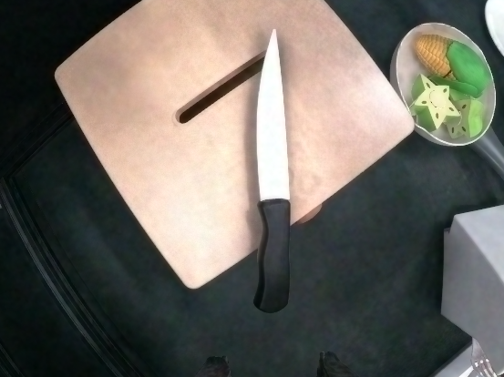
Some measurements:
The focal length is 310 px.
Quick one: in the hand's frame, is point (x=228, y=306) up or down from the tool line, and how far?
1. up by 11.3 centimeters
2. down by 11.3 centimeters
2
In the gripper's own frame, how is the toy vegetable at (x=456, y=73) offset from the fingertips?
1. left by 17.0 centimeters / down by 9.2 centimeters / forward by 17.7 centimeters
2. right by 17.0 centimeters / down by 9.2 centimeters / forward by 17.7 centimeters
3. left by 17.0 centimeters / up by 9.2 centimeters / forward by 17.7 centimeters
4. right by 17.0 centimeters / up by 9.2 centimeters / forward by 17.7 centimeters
4
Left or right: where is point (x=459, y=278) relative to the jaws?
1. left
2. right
2
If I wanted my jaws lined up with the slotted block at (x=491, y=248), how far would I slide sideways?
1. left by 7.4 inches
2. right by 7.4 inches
2
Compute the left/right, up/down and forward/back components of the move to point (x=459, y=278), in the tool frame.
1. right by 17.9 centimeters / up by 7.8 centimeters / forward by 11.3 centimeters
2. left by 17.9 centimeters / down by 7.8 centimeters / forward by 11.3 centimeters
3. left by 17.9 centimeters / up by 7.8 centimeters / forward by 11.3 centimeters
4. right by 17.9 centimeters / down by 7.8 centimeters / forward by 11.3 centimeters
4
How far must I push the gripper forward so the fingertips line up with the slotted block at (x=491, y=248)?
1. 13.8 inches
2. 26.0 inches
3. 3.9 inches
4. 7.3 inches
3
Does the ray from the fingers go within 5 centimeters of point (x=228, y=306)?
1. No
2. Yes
1
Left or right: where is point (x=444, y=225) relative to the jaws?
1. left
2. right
2
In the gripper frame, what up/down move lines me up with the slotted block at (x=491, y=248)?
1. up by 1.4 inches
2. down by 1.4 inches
2
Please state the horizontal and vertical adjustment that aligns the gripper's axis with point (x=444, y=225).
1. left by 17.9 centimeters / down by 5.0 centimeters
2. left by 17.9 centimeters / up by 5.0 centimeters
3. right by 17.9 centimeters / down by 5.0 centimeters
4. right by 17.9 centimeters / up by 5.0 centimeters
3
